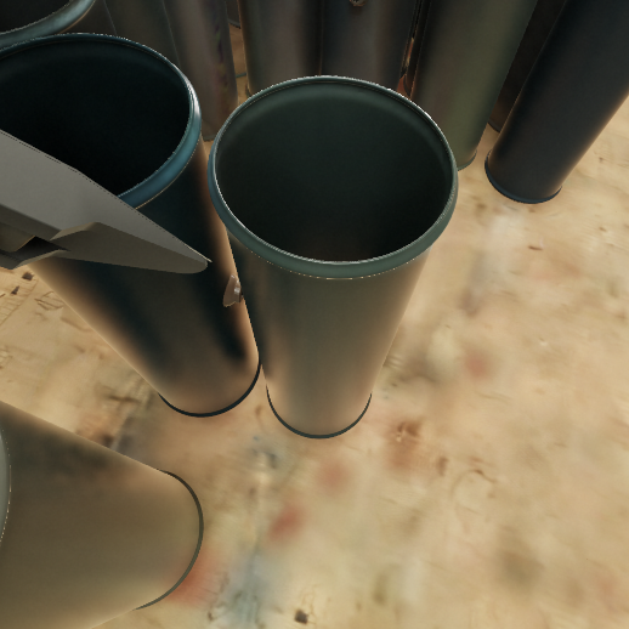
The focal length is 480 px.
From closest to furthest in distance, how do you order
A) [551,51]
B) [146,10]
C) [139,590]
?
1. [139,590]
2. [146,10]
3. [551,51]

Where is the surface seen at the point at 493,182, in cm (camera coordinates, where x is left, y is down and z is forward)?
(-19.5, -14.3, 49.7)

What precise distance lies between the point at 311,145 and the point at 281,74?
32.6cm

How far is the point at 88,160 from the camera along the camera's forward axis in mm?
234

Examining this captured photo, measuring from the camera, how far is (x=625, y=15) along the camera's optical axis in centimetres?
30.5

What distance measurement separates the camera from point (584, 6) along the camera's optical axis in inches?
12.68

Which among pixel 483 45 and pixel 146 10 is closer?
pixel 146 10

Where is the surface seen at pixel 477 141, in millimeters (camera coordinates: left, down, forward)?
(-173, -183, 481)

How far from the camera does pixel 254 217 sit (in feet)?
0.750

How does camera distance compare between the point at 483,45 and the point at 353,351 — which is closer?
the point at 353,351

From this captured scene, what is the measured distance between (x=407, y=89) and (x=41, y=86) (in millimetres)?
455

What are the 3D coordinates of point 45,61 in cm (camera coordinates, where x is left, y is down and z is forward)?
(10.4, -9.9, 18.6)

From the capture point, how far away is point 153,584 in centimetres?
27.9

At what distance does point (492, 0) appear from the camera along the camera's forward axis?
0.334 m

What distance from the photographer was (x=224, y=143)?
17.3 cm

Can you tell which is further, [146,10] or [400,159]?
[146,10]

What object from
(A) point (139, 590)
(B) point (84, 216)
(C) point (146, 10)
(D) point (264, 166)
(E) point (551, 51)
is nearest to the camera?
(B) point (84, 216)

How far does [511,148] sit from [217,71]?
296mm

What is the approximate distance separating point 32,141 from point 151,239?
0.152 metres

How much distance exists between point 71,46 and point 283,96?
8.5cm

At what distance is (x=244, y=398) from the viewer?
0.400m

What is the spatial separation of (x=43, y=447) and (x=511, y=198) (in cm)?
47.6

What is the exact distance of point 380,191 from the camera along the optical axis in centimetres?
22.7
